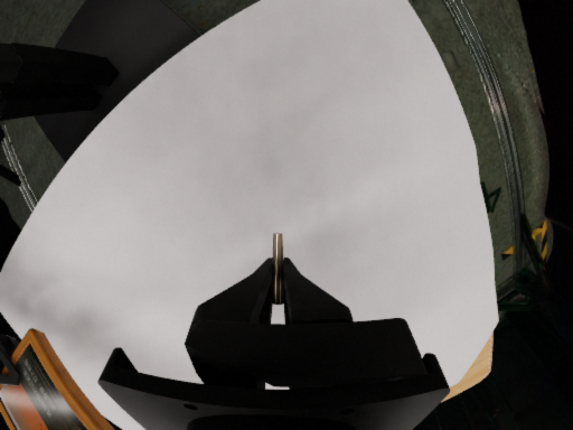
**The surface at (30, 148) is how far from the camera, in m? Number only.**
0.876

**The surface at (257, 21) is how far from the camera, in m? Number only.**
0.143

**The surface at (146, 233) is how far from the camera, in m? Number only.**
0.201

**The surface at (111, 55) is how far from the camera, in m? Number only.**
0.553

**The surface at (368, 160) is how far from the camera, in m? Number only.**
0.176

